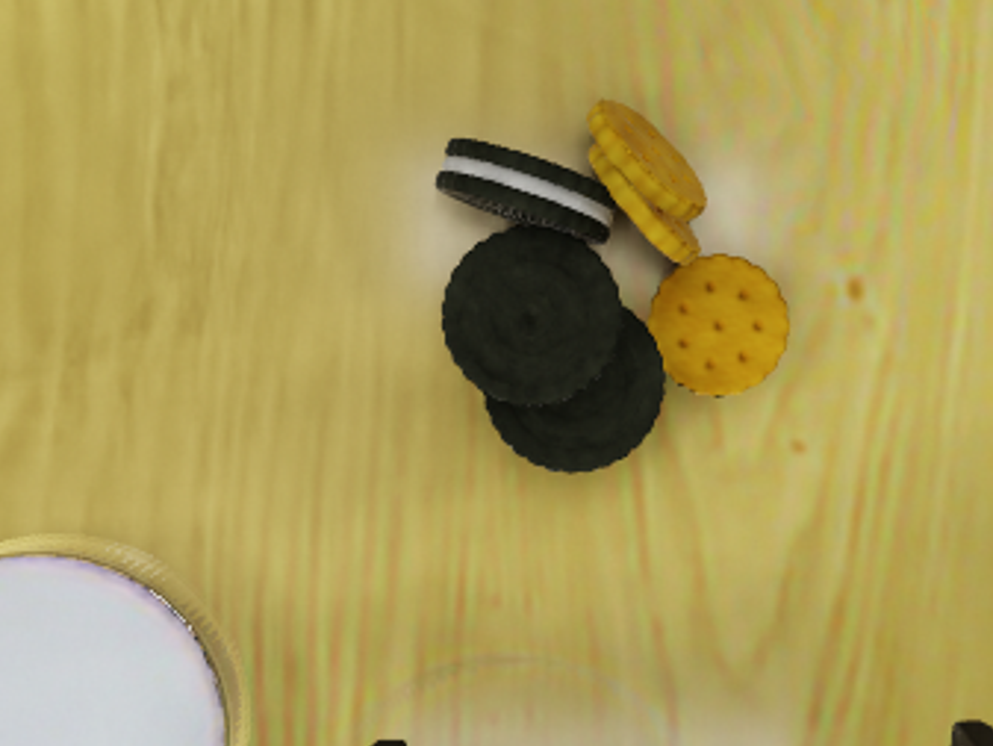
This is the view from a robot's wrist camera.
What distance is the black sandwich biscuit at x=502, y=325 from the camera at (centimetres)? Digits only.
Answer:
23.8
width of the black sandwich biscuit at x=502, y=325 (centimetres)? Digits only.
Answer:
3.9
